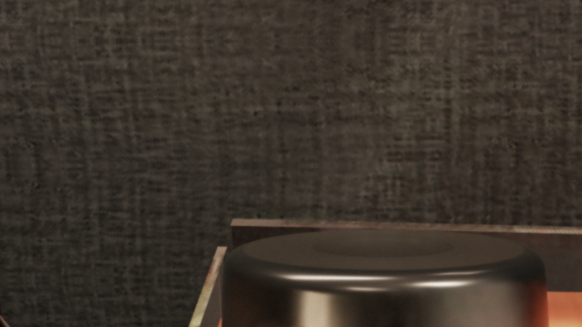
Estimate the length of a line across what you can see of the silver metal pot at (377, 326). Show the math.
Real span ≈ 8.2 cm
Opposite edges: (221, 326), (548, 326)
Span in pixels = 548 − 221 = 327 px
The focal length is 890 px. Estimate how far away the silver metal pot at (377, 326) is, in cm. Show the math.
Depth = focal length × real span ÷ span in pixels = 890 × 8.2 ÷ 327 = 22.3 cm
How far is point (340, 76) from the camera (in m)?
0.339
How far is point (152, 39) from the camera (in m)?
0.335
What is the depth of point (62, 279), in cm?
36.2
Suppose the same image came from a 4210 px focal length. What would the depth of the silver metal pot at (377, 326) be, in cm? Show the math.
Depth = focal length × real span ÷ span in pixels = 4210 × 8.2 ÷ 327 = 105.6 cm
